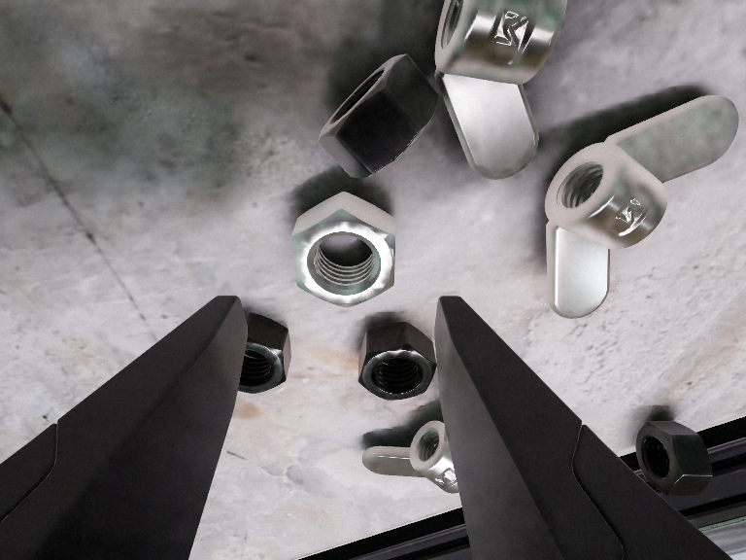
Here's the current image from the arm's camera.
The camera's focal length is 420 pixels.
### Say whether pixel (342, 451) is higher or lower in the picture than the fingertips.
lower

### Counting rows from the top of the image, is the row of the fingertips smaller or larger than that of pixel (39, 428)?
smaller

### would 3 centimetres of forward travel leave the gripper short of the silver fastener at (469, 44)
no

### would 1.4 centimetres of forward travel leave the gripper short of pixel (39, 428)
yes

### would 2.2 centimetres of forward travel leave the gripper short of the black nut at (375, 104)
no

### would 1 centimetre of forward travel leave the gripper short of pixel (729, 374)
yes

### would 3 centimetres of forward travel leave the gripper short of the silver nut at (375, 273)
no

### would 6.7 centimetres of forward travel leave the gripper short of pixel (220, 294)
no

